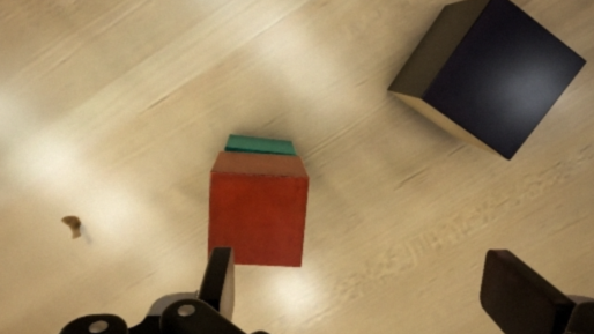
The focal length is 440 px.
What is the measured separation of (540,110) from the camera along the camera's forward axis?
253mm

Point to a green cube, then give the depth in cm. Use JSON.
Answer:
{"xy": [254, 143], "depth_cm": 28.8}

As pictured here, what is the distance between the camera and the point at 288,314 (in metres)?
0.35

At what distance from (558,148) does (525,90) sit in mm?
110

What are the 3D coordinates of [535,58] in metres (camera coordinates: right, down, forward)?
(0.129, -0.059, 0.245)

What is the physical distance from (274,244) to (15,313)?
0.779 ft

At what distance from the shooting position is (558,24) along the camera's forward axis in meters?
0.31

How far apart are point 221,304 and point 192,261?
228mm

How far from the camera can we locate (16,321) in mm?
333

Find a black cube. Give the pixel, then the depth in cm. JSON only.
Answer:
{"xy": [497, 46], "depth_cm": 24.2}

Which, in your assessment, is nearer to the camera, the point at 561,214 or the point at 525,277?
the point at 525,277

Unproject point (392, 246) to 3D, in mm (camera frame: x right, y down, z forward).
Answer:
(73, 61, 341)

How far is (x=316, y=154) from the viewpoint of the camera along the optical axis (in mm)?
319

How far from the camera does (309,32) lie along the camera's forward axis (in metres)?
0.30

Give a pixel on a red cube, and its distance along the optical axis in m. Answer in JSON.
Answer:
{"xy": [238, 188], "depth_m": 0.222}

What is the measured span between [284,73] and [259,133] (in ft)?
0.15

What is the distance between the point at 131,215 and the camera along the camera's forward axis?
320 millimetres

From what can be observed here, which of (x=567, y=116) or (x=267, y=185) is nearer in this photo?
(x=267, y=185)

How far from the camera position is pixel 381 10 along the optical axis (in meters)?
0.30

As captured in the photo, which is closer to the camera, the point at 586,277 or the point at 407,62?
the point at 407,62
